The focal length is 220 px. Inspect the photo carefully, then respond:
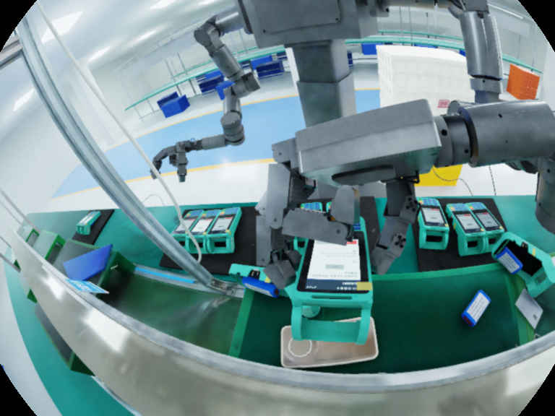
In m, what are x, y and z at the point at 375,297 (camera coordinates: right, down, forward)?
(0.180, 0.164, 0.353)

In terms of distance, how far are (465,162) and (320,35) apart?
475 millimetres

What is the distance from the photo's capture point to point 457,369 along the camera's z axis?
0.16 metres

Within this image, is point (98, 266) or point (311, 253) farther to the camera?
point (98, 266)

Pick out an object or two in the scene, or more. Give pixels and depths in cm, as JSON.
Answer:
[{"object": "teal terminal", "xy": [350, 267], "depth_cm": 20.9}]

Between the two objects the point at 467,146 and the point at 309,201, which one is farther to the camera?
the point at 309,201

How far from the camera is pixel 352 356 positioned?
28.5 centimetres

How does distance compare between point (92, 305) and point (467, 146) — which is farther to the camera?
point (92, 305)

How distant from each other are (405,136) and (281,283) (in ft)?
0.54

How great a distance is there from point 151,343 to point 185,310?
258 millimetres

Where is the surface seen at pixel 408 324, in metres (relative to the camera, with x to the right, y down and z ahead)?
(0.230, 0.205, 0.299)

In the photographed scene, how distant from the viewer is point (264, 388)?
8.80 inches

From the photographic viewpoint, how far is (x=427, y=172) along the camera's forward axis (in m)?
0.17

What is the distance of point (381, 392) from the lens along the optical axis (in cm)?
18.2

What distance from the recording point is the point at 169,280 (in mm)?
622

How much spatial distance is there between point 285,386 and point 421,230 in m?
0.47

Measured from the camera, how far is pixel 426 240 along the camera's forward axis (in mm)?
488

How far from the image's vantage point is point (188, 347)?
284mm
